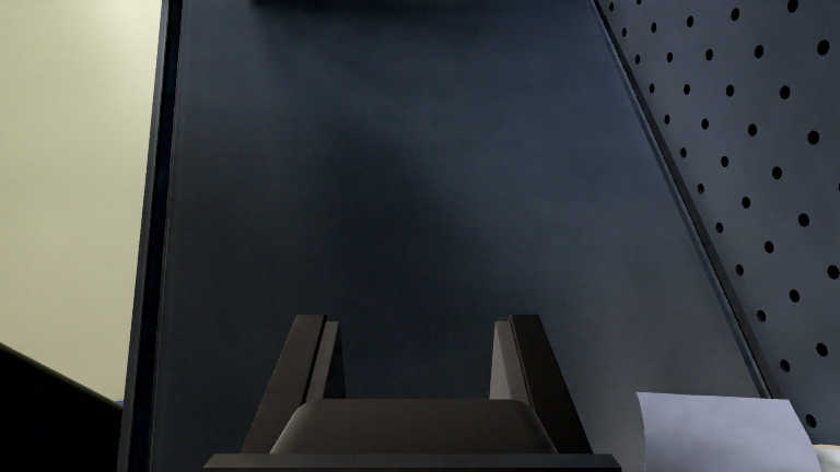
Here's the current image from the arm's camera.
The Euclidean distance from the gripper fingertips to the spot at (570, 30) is 309 millimeters.
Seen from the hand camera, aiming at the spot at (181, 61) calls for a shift up.
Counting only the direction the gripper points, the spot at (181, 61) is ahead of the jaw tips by 250 millimeters.
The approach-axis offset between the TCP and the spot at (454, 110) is 227 millimeters.
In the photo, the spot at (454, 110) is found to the right of the gripper.
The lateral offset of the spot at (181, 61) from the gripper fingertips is 145 millimeters to the left.
